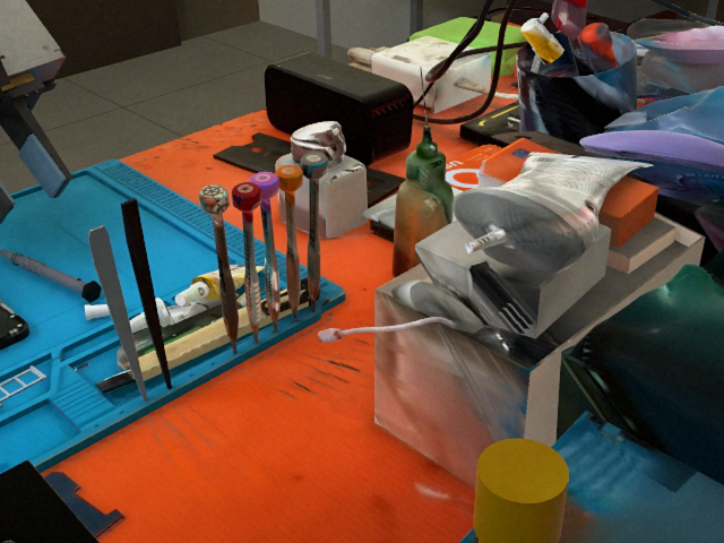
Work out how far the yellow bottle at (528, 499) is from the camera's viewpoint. Approx. 24.7cm
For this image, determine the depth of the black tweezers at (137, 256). Approx. 47.1cm
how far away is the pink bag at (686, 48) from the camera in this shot Approx. 62.2cm
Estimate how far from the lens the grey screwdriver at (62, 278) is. Approx. 62.0cm
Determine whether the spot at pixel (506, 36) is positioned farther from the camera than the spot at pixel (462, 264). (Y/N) Y
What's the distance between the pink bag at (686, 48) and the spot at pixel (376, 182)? Approx. 26.2cm
